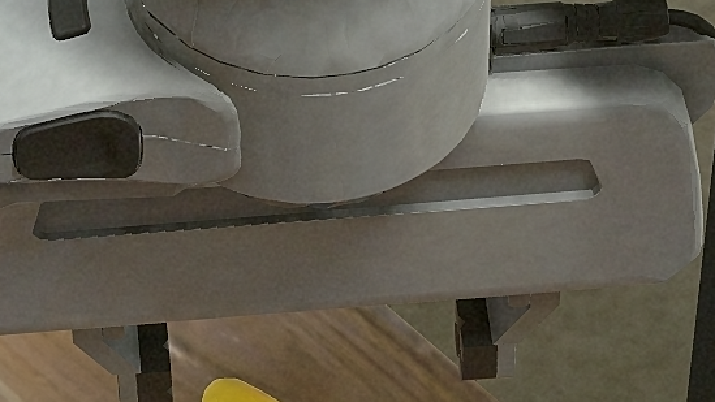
[request] From the camera's point of view, which is nearer: the spot at (581, 318) or the spot at (285, 306)? Return JSON.
[reply] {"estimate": "spot at (285, 306)"}
[request] How far from the camera would you say the spot at (47, 342) is? (in inches) Return JSON.
[reply] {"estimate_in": 47.0}
[request] How far is it from the spot at (28, 3) over to the spot at (7, 121)? (in inches) Return JSON.
[reply] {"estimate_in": 1.4}
[request] how far away is the spot at (192, 146) from the spot at (285, 306)
(in inches) Return JSON.
[reply] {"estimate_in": 3.6}
[request] Tell me the distance between the camera and the spot at (280, 180). (in inches) Return JSON.
[reply] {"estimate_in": 36.3}
[request] In the actual world, the spot at (47, 342) is how far from the spot at (581, 318)? (in inches) Return JSON.
[reply] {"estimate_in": 45.4}
[request] Could you check if the spot at (192, 146) is closer to the camera than 20 inches? Return JSON.
[reply] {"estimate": false}
